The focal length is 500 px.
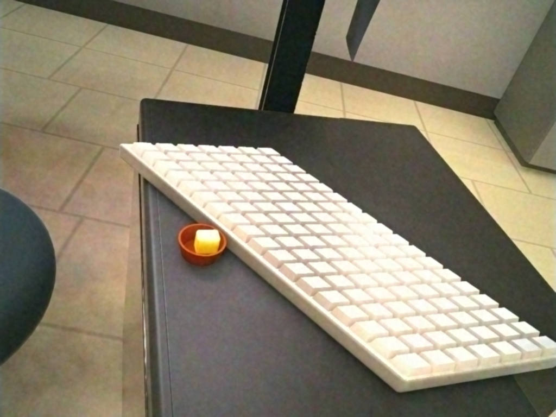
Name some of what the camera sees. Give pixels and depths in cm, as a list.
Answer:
- yellow block (209,238): 42.9 cm
- keyboard (251,191): 49.3 cm

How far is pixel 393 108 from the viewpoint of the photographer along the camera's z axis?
83.90 inches

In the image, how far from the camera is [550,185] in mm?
1894

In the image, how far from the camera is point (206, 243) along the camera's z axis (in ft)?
1.41

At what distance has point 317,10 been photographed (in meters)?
0.69

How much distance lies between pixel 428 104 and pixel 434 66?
172 mm

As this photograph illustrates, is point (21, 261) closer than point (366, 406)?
No

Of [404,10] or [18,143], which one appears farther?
[404,10]

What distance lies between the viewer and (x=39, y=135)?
1.39m

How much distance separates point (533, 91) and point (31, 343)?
193.8 cm

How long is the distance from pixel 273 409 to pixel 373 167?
0.38 metres

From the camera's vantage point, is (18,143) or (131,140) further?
(131,140)

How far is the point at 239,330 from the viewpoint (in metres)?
0.39

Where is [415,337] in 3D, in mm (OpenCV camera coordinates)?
(107, 100, 387)

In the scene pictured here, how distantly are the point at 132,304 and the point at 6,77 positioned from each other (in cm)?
133.1

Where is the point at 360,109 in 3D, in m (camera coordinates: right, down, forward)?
(0.337, -0.404, 2.035)

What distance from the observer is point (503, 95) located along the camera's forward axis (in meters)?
2.20

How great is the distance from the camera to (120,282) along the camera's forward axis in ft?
3.43
